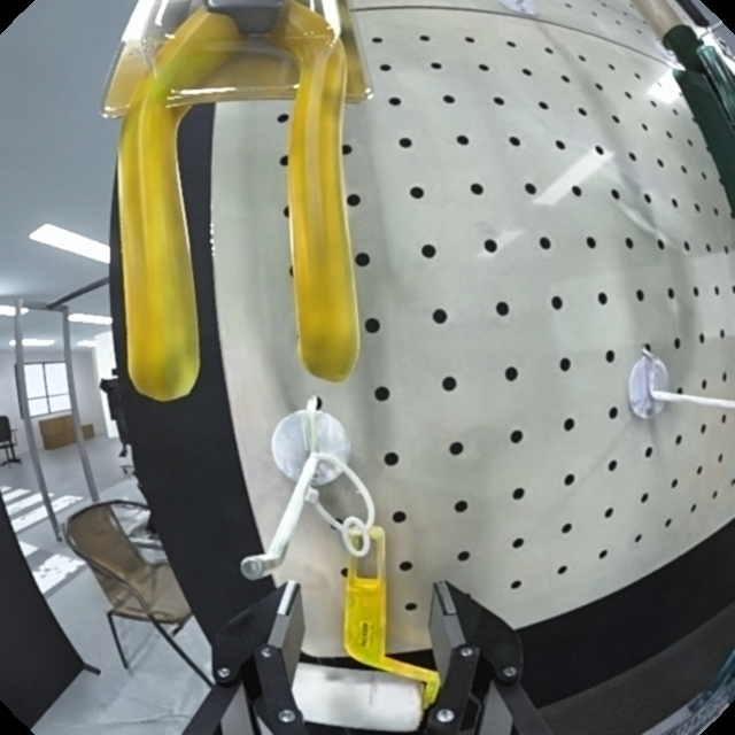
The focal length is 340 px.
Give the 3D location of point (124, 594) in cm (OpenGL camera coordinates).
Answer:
(-94.0, -87.8, -87.7)

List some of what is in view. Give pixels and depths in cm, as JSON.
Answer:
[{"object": "white paint roller", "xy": [333, 705], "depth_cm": 12.4}]

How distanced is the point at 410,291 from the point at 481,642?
13.5 cm

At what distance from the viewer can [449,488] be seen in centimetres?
14.5

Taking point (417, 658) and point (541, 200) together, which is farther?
point (417, 658)

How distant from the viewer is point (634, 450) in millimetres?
142

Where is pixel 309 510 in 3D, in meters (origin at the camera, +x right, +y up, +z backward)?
(-0.027, -0.066, -0.147)

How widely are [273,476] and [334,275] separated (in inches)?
4.40

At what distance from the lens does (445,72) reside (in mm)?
136

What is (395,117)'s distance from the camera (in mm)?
138

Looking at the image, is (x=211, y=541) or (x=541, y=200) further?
(x=211, y=541)

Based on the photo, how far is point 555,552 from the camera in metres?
0.145

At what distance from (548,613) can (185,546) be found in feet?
0.805

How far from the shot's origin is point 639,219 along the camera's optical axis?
0.137 m

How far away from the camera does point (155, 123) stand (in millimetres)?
52

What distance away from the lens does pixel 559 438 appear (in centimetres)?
14.3

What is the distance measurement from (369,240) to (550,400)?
10.9 cm
